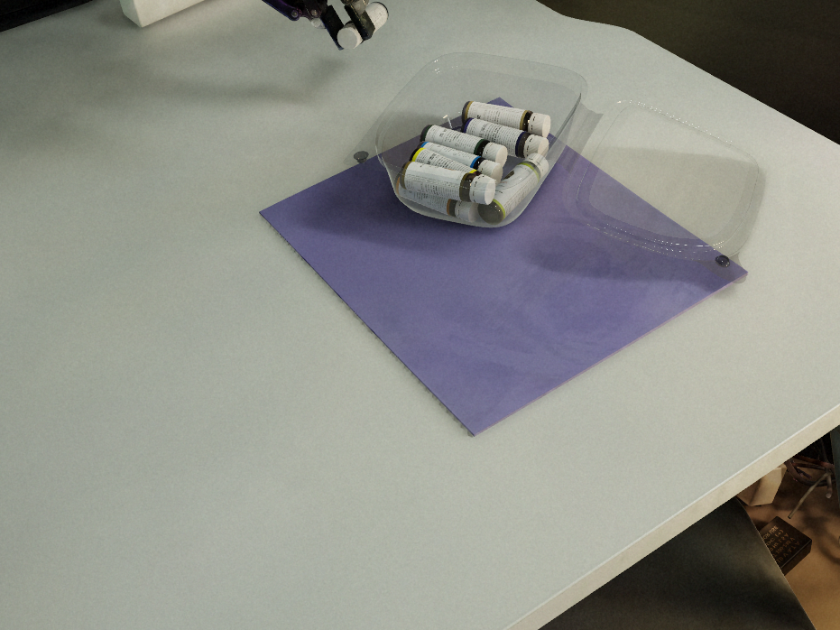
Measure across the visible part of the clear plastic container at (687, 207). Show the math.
True size ≈ 32.9 cm
Edges: (379, 116), (765, 200)
Apparent size = √((765 − 379)² + (200 − 116)²) = 395 px
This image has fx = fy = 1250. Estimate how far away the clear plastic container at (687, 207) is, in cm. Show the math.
Depth = focal length × true size ÷ apparent size = 1250 × 32.9 ÷ 395 = 104.1 cm
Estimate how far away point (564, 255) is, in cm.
99.3
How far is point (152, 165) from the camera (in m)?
1.159
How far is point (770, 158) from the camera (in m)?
1.060
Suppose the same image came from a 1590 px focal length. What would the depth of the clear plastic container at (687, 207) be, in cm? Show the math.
Depth = focal length × true size ÷ apparent size = 1590 × 32.9 ÷ 395 = 132.4 cm
